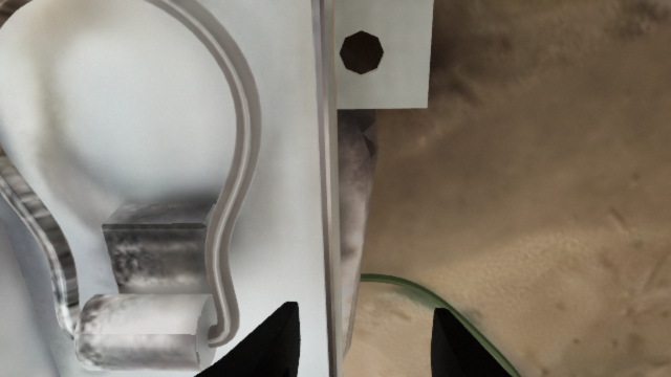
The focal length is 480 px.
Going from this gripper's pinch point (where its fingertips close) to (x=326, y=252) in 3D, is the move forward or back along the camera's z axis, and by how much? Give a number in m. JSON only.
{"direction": "back", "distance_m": 0.036}

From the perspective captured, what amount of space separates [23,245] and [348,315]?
10.0cm

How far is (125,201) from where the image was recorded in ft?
0.441

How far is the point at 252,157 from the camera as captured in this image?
102mm

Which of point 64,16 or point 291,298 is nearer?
point 64,16

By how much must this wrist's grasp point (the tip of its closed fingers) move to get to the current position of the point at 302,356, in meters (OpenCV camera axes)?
(-0.018, 0.023, 0.044)

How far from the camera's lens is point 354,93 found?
0.120 m

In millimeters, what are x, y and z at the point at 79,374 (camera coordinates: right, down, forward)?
(-88, 64, 165)

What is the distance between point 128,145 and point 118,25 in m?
0.030

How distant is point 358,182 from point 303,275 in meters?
0.034

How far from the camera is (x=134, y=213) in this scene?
12.9 centimetres

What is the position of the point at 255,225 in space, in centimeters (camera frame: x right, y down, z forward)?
(-2.3, 1.1, 13.7)

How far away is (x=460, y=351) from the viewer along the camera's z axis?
8.5cm

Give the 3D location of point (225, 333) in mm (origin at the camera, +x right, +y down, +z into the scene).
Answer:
(-27, 36, 118)

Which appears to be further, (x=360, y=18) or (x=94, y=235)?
(x=94, y=235)

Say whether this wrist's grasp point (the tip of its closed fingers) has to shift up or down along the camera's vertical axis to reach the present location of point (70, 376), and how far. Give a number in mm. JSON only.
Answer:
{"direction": "down", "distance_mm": 32}

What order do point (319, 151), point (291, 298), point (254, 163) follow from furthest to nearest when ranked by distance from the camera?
point (291, 298) > point (254, 163) > point (319, 151)

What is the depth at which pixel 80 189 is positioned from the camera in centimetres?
13.3

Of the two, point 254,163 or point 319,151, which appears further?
point 254,163

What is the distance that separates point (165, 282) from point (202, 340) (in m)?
0.023

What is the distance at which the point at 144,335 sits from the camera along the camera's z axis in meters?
0.113

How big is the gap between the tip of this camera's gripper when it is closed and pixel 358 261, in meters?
0.033

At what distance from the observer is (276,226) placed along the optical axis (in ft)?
0.449

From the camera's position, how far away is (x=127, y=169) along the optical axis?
5.12 inches

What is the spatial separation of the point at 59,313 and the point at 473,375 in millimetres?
99

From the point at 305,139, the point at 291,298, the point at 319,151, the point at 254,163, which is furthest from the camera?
the point at 291,298

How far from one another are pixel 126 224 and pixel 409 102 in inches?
3.09
